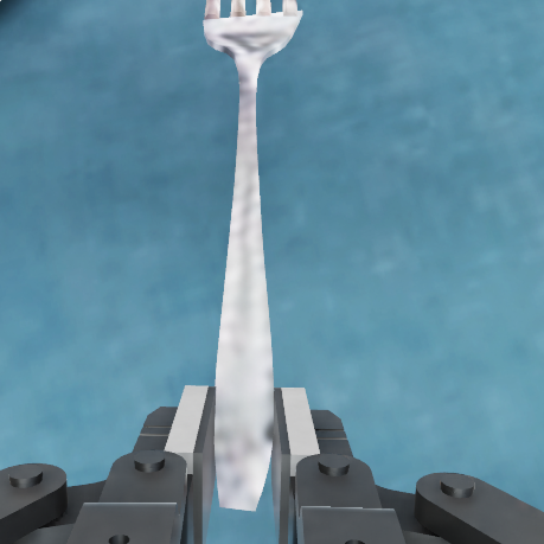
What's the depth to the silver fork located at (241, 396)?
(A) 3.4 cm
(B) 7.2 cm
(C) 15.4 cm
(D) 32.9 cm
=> (C) 15.4 cm
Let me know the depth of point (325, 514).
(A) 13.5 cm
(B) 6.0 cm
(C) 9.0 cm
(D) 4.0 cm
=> (C) 9.0 cm
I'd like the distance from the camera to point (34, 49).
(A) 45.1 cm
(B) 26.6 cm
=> (B) 26.6 cm
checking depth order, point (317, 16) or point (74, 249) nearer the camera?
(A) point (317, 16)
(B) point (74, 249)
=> (B) point (74, 249)
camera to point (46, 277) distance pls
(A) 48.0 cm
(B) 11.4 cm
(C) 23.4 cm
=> (C) 23.4 cm
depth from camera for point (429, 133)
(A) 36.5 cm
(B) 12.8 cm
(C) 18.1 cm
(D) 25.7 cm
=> (D) 25.7 cm
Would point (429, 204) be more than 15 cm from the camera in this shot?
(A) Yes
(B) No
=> (A) Yes
